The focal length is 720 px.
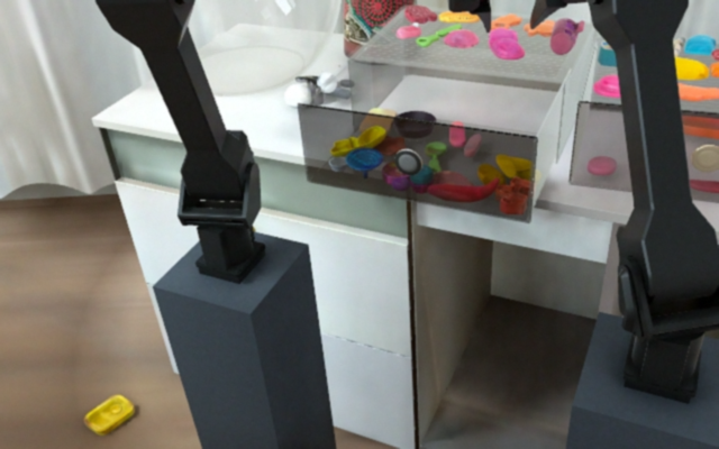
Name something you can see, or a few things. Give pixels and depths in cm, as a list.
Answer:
- mauve rounded cylinder [569,34]: 101.6 cm
- yellow rectangular block [97,423]: 153.5 cm
- red marbled toy [421,18]: 117.6 cm
- bright pink lumpy toy [510,47]: 103.7 cm

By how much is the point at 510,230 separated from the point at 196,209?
455mm

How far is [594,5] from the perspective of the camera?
65.6cm

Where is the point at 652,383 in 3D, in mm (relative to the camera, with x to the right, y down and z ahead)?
(275, 149, 681)

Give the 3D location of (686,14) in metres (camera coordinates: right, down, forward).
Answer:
(0.763, -0.491, 1.689)

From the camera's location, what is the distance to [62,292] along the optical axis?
6.276ft

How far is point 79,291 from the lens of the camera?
1912 millimetres

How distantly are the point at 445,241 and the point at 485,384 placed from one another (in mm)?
395

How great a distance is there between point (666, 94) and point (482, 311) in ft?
3.595

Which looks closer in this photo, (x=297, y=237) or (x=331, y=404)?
(x=297, y=237)

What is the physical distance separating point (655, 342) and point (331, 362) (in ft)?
2.614

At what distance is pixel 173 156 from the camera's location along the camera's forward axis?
1.259 metres

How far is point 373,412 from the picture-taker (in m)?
1.400

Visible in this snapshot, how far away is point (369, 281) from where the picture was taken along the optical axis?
1202 millimetres

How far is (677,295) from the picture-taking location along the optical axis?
2.102ft

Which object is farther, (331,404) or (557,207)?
(331,404)

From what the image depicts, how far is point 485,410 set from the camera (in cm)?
145.1

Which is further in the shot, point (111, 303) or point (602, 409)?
point (111, 303)
